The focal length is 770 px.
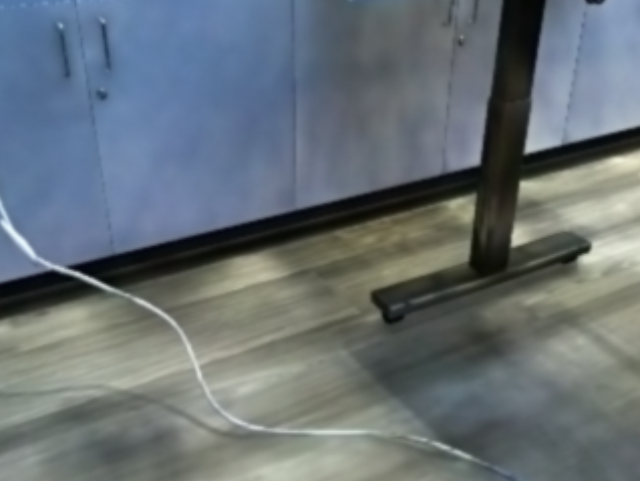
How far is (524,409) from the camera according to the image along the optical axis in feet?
4.805

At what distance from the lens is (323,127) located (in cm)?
197.1

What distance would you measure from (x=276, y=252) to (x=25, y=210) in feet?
2.076

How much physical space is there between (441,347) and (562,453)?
370 mm

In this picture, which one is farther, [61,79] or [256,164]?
[256,164]

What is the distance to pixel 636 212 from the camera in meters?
2.245

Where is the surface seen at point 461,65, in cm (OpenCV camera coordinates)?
(38.8, -47.5, 212.0)

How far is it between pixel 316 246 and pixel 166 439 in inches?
31.18

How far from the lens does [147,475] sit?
1311 millimetres

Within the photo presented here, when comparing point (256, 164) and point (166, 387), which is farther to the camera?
point (256, 164)

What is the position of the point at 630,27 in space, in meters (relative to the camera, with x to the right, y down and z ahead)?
(0.966, -0.659, 2.405)

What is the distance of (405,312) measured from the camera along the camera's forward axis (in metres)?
1.678

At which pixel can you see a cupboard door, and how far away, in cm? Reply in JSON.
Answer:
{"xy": [218, 97], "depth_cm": 179.0}

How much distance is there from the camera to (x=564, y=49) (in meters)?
2.297

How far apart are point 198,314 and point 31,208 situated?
16.70 inches

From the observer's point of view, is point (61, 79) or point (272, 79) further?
point (272, 79)

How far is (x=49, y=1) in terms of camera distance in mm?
1527

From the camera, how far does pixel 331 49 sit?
6.201ft
